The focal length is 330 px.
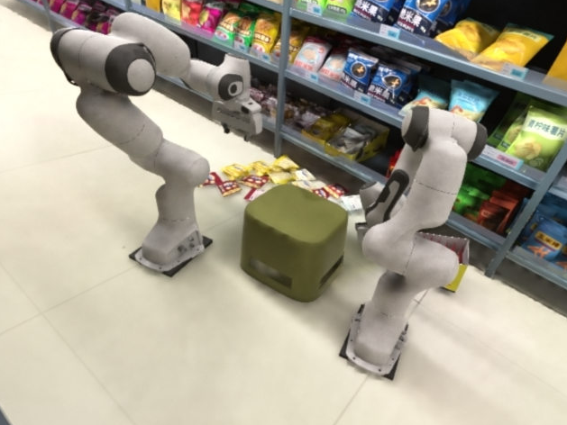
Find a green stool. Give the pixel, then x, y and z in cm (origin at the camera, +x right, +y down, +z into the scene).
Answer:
[305, 250], at (7.9, 11.6, 99.6)

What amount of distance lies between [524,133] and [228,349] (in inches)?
45.30

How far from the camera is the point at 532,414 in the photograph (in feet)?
2.667

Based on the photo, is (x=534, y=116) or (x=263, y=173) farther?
(x=263, y=173)

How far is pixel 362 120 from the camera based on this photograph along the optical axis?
5.737ft

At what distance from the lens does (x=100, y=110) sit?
0.832 meters

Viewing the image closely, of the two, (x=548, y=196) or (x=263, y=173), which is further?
(x=263, y=173)

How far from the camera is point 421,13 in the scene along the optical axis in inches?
42.67

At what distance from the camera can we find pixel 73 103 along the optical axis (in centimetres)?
219.1

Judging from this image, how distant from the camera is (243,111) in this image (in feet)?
4.078

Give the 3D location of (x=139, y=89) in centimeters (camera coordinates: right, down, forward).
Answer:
(-29.1, -26.3, 80.5)

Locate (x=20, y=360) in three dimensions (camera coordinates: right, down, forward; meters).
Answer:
(-0.619, 0.367, 0.967)

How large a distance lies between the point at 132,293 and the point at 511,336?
125.6cm

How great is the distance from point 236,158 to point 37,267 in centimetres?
94.5

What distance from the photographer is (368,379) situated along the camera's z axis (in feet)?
2.974

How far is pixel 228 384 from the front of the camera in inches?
35.65

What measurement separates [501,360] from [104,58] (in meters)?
1.327

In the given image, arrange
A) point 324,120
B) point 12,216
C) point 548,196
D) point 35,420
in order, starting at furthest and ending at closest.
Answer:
point 324,120 → point 12,216 → point 548,196 → point 35,420
